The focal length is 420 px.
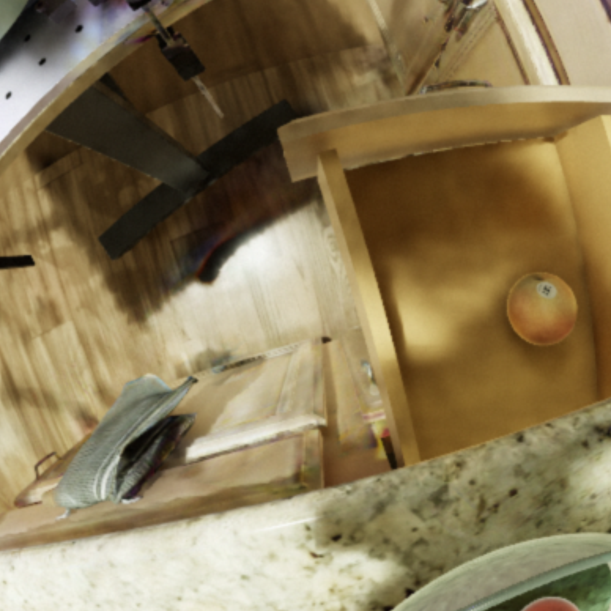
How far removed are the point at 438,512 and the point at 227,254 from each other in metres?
0.98

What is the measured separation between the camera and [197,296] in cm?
114.0

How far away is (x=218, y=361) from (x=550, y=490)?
3.337 ft

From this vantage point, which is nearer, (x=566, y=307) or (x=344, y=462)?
(x=566, y=307)

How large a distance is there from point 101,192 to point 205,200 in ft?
1.07

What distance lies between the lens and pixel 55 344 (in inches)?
45.75

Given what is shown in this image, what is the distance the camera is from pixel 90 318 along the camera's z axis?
115.2cm

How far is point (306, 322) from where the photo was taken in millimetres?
1139

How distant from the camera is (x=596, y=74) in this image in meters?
0.32

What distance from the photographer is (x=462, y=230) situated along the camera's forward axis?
0.38 meters

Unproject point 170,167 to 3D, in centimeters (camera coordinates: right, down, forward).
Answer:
(-27.2, -29.4, 81.2)

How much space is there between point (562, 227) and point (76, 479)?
55.4cm

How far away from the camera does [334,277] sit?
112.7cm

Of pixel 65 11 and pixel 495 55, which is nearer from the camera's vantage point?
pixel 65 11

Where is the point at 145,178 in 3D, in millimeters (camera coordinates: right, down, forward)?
(-446, -379, 1113)

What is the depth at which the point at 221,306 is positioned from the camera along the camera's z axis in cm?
114.1

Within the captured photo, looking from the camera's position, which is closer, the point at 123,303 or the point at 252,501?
the point at 252,501
